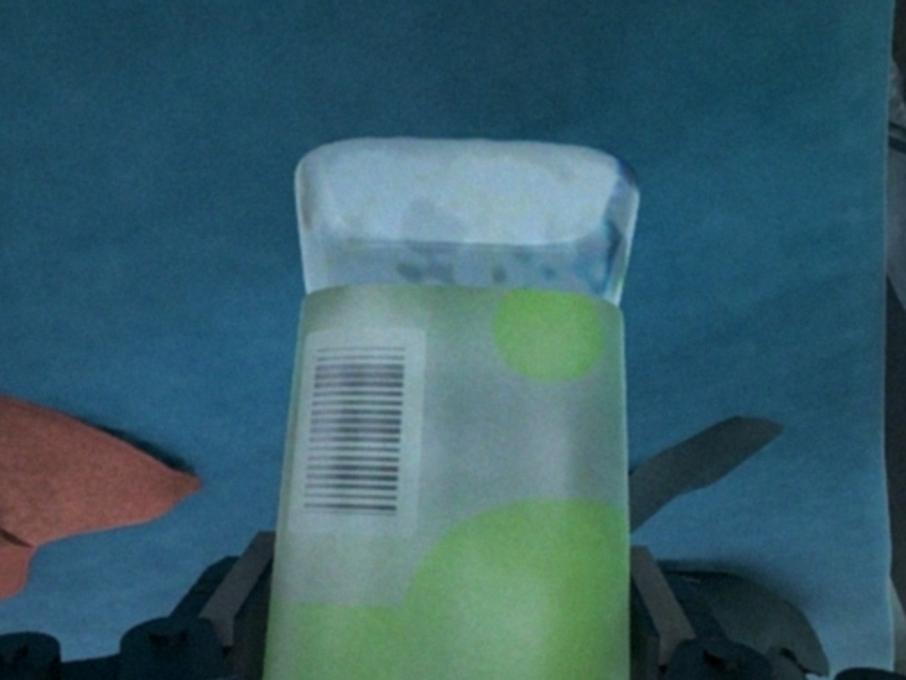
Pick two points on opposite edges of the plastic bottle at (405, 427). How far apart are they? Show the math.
Actual size ≈ 5.3 cm
Endpoints: (287, 425), (625, 432)
Size in pixels = √((625 − 287)² + (432 − 425)²) = 338 px
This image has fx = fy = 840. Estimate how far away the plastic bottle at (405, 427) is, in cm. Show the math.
Depth = focal length × actual size ÷ size in pixels = 840 × 5.3 ÷ 338 = 13.2 cm
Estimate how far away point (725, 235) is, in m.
0.237
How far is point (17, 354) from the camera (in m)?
0.256
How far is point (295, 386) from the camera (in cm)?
13.4
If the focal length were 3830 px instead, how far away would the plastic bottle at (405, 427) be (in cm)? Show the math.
Depth = focal length × actual size ÷ size in pixels = 3830 × 5.3 ÷ 338 = 60.1 cm
